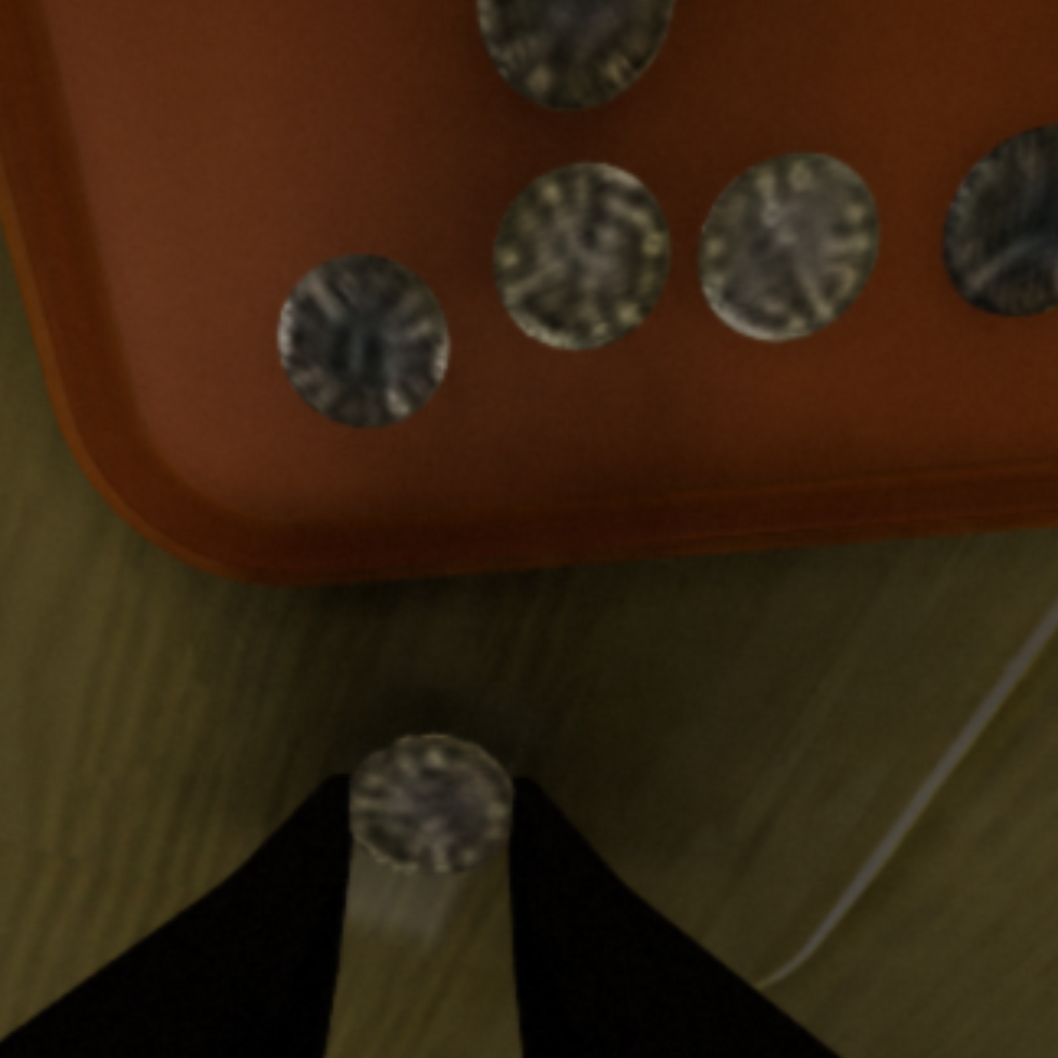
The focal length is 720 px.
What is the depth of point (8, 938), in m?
0.152
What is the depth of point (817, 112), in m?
0.098
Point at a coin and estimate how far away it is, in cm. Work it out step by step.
Location: (403, 808)
Opposite edges: (350, 804), (512, 804)
Apparent size = 512 - 350 = 162 px
Physical size ≈ 2.4 cm
Distance = focal length * physical size / apparent size = 720 * 2.4 / 162 = 10.7 cm
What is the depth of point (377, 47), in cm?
9.5
